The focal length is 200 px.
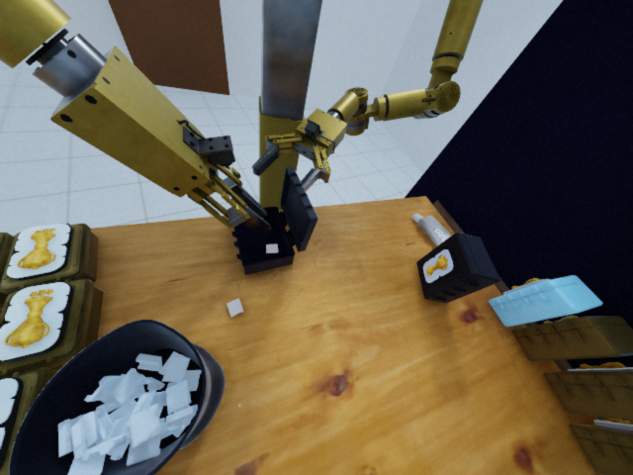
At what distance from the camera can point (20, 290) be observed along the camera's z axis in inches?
9.14

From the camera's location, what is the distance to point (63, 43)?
12.9cm

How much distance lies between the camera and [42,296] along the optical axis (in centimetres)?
22.1

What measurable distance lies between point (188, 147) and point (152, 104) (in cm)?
4.0

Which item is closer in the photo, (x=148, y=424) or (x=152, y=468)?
(x=152, y=468)

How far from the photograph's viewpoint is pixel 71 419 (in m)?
0.15

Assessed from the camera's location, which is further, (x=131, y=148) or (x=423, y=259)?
(x=423, y=259)

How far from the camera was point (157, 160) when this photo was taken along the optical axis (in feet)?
0.56

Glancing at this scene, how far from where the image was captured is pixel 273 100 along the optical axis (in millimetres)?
635

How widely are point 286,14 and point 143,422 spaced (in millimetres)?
779

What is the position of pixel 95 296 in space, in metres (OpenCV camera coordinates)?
(-0.298, 0.079, 0.263)

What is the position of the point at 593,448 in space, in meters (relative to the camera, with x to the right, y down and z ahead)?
(0.425, 0.323, 0.298)

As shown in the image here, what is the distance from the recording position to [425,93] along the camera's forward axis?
53.2cm

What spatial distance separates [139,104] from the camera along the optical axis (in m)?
0.16

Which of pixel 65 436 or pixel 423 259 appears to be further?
pixel 423 259

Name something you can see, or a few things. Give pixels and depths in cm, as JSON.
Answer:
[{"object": "light blue box", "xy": [546, 295], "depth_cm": 34.8}, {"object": "black trophy box", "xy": [294, 206], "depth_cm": 36.1}, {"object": "white block", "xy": [151, 446], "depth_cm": 15.3}, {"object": "olive box", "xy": [604, 390], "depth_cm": 29.8}]

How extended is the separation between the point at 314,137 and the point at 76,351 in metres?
0.46

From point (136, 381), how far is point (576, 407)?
63.4 centimetres
